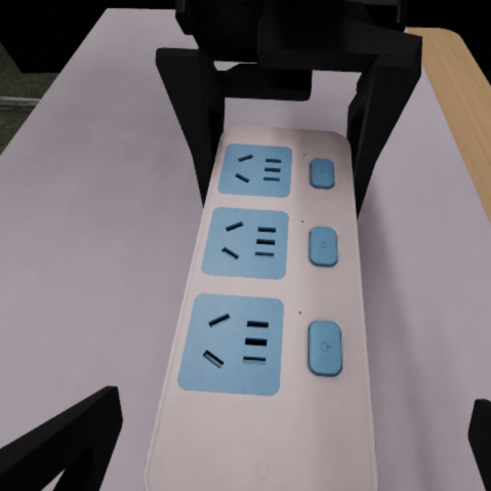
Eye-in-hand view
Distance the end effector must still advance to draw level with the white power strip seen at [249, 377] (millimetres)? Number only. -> 17
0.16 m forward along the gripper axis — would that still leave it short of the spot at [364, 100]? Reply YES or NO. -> NO.
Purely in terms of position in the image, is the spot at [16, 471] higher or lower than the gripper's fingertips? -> Lower.
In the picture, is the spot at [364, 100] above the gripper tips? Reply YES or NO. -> YES.
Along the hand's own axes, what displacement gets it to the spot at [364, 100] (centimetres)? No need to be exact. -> right by 3, then up by 8, then forward by 10
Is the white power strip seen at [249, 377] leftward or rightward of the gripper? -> left
